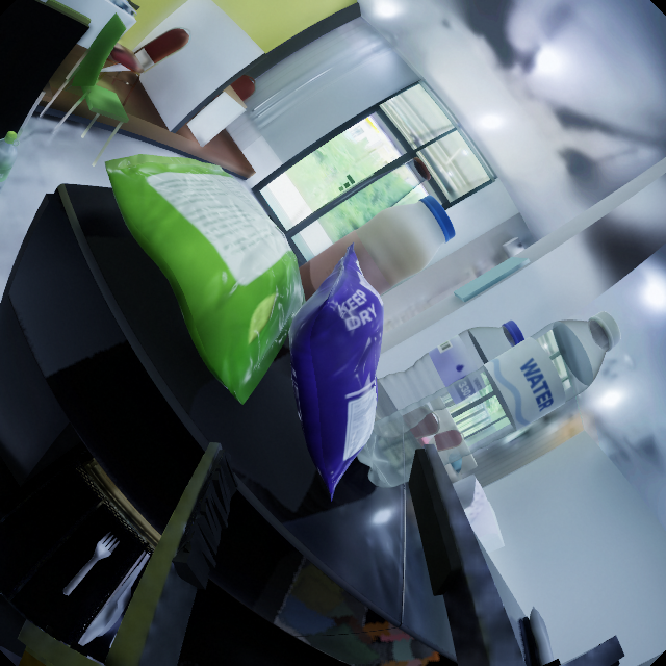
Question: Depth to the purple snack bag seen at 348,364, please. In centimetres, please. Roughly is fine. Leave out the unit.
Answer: 16

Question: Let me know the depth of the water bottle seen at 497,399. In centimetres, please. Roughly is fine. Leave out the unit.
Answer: 20

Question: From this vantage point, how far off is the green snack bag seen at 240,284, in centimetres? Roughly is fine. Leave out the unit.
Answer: 13

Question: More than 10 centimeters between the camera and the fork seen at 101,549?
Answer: Yes.

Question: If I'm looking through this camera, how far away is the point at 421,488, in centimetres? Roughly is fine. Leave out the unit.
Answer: 9

